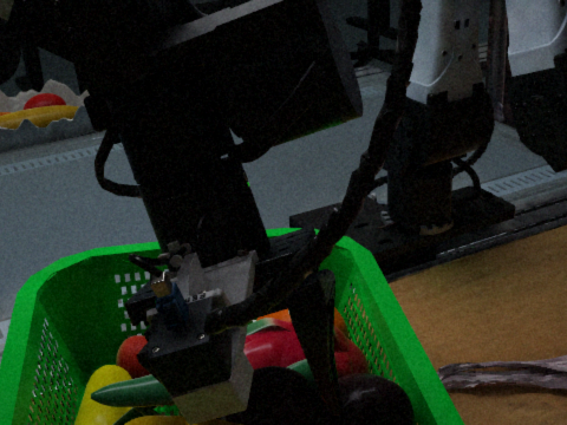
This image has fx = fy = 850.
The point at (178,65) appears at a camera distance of 43 centimeters.
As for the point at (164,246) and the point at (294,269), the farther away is the point at (164,246).
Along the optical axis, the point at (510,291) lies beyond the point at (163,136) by 36 centimeters.
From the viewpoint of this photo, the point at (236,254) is 44 centimeters away.
